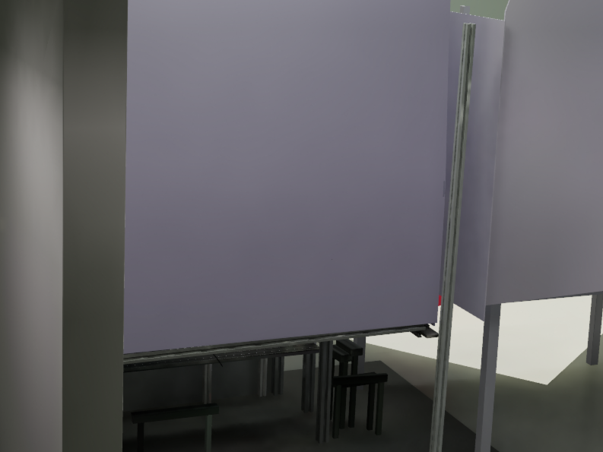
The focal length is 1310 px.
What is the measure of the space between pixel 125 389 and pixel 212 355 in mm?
543

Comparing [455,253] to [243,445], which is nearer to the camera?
[455,253]

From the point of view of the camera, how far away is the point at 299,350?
4976 mm

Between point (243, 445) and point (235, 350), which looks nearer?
point (235, 350)

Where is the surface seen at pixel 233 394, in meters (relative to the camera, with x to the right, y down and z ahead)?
(-0.281, 0.695, 5.442)

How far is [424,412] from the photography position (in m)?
5.367

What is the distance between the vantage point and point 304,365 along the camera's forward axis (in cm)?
527.7

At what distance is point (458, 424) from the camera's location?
5.263 metres

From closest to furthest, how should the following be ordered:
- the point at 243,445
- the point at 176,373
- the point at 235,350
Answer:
1. the point at 235,350
2. the point at 243,445
3. the point at 176,373

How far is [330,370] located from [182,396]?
0.725 meters

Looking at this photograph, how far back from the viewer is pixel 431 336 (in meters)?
4.165

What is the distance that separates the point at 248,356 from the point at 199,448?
15.57 inches

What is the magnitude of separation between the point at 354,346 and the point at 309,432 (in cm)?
37.7

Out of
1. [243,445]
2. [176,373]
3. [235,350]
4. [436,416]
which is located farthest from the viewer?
[176,373]

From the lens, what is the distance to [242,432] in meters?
5.108

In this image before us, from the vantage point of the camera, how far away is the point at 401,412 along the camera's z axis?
5358 millimetres

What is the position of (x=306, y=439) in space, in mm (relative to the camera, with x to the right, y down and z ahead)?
(18, 820, 5065)

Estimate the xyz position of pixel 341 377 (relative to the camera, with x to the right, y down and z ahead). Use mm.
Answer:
(154, 581, 5025)

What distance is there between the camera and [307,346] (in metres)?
5.022

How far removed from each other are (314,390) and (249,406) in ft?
1.097

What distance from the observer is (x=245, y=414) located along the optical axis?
5286 mm

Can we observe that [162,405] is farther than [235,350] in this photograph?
Yes

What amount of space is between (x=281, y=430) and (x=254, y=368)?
389mm
